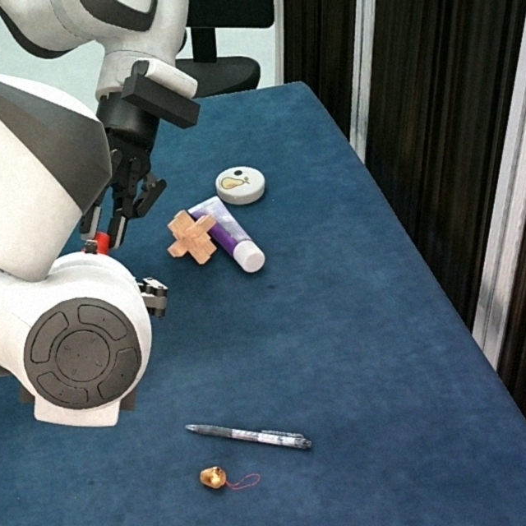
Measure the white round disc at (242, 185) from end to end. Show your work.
Real size ≈ 7.0 cm
Edges: (216, 185), (264, 185)
Size in pixels = 264 − 216 = 48 px
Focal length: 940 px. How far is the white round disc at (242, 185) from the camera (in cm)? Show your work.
Depth = focal length × real size / size in pixels = 940 × 7.0 / 48 = 137.1 cm
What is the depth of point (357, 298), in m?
1.197
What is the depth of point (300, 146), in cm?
146.7
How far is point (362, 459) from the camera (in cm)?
101.1
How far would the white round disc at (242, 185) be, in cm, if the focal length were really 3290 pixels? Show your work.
Depth = focal length × real size / size in pixels = 3290 × 7.0 / 48 = 479.8 cm
